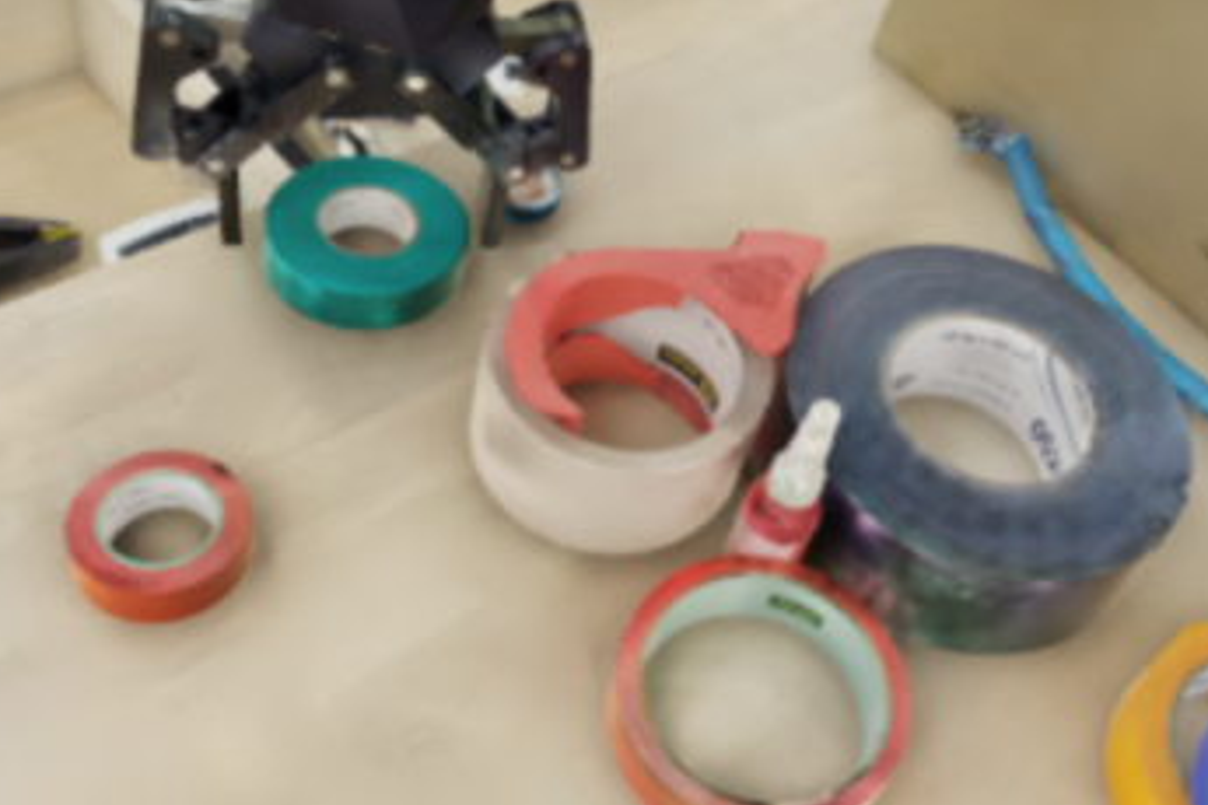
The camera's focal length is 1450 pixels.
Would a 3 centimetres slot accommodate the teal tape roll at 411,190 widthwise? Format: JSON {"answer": false}
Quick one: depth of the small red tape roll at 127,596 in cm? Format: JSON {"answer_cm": 42.7}
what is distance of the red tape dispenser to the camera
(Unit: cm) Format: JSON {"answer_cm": 49.7}
